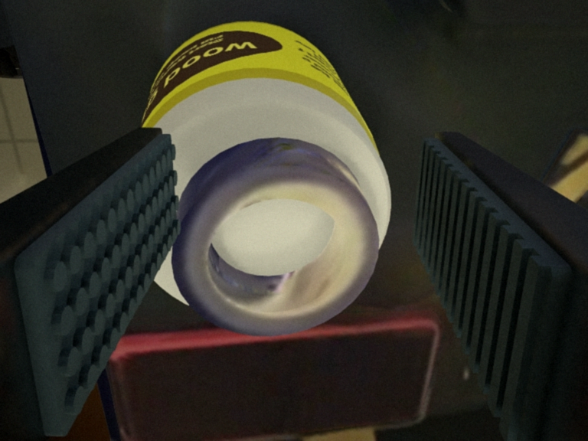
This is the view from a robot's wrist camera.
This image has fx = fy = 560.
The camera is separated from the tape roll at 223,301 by 5.9 inches.
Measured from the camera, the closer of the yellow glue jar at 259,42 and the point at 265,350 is the yellow glue jar at 259,42.
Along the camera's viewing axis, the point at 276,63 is 6.2 inches out.
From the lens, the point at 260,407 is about 11.8 inches away.
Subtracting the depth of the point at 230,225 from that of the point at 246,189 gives -1.0 inches.
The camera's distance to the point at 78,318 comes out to 2.6 inches.
